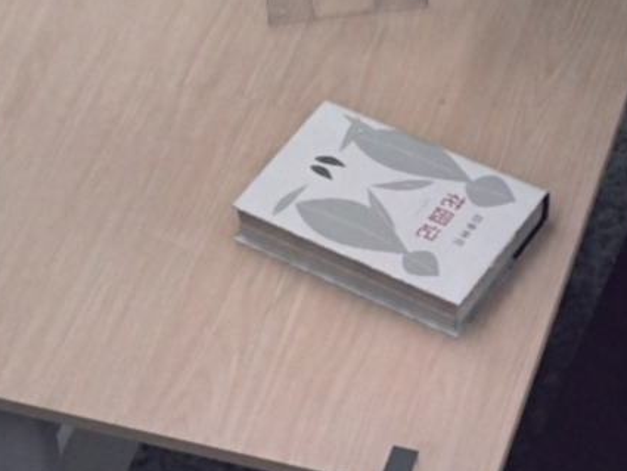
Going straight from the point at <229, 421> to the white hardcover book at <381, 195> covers 0.8 ft.
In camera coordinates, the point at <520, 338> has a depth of 7.5 ft.
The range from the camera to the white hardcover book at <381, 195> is 7.6 ft.
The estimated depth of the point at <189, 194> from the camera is 7.8 ft.
